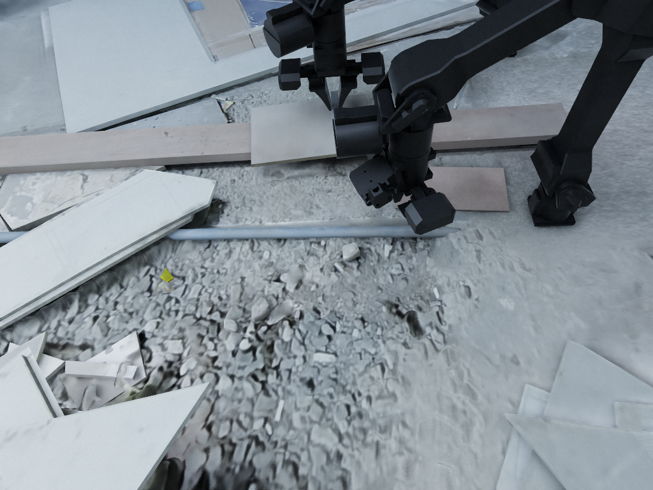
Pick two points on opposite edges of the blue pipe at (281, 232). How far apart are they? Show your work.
Actual size ≈ 50.4 cm
Edges: (167, 234), (457, 231)
Size in the image = sqrt((457 - 167)^2 + (234 - 231)^2) = 290 px
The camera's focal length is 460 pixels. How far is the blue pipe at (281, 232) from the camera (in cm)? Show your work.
Distance from the camera = focal length * actual size / size in the image = 460 * 50.4 / 290 = 79.9 cm
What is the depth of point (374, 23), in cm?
110.5
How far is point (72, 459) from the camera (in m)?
0.470
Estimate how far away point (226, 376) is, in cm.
68.0
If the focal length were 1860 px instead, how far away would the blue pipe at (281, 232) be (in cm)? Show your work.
Distance from the camera = focal length * actual size / size in the image = 1860 * 50.4 / 290 = 323.3 cm
